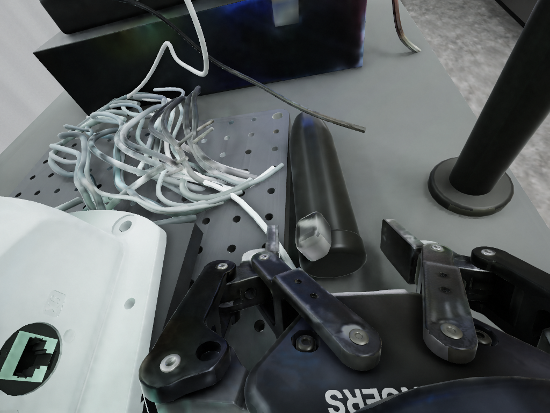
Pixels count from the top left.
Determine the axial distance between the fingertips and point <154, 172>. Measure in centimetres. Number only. 5.2
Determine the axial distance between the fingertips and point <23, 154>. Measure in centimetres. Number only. 21.7
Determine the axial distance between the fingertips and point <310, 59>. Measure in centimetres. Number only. 20.2
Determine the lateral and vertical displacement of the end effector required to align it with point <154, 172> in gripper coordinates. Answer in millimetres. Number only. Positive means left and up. [+131, +31]
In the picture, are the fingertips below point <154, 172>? yes
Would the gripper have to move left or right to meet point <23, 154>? left
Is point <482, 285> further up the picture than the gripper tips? no
